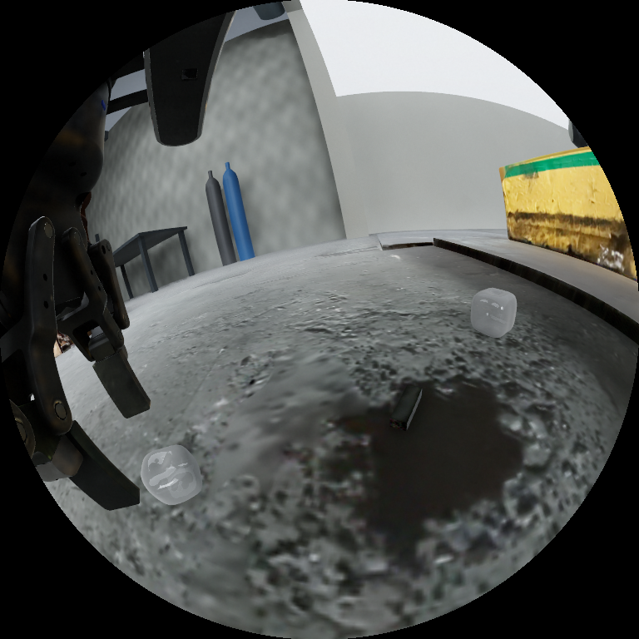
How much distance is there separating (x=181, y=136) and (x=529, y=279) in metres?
0.51

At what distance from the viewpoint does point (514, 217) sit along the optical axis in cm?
57.0

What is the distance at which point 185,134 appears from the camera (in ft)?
0.25

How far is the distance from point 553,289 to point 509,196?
2.250 ft

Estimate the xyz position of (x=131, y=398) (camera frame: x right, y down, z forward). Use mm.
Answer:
(-106, 45, 87)

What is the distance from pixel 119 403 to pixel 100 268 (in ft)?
0.26

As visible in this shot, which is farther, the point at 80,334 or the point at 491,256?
the point at 491,256

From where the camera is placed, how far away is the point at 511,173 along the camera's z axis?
1.590ft

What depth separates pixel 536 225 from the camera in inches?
18.00

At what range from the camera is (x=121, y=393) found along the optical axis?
0.08 metres

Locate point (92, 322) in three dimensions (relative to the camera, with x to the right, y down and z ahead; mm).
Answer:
(-120, 2, 73)

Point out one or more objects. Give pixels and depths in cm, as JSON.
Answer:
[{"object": "dark rectangular block", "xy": [396, 422], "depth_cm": 11.3}]

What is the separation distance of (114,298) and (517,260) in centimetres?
58.5

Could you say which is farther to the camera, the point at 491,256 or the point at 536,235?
the point at 536,235

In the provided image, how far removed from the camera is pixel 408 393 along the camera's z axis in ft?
0.43

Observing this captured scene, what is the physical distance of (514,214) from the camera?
56.3 centimetres

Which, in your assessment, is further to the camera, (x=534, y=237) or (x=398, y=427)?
(x=534, y=237)

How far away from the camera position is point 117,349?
0.277ft
